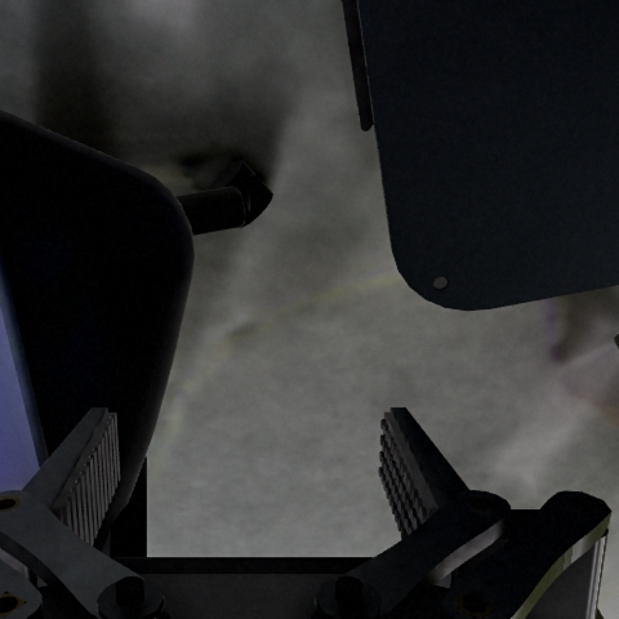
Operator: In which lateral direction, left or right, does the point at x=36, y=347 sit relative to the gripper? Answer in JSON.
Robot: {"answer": "left"}
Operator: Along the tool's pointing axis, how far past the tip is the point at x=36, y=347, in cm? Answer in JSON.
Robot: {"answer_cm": 9.9}
